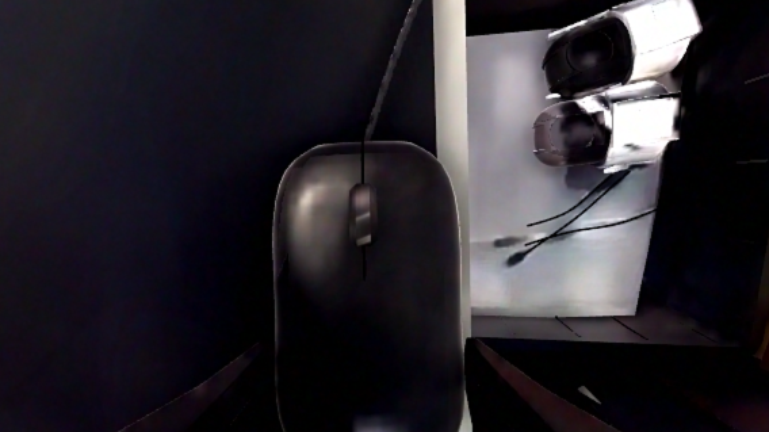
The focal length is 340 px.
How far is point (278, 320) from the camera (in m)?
0.096
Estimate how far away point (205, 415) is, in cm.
6.8
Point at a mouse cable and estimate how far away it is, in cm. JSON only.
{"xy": [378, 100], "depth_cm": 10.3}
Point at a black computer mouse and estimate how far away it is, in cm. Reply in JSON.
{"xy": [402, 346], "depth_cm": 8.4}
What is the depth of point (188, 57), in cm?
11.1
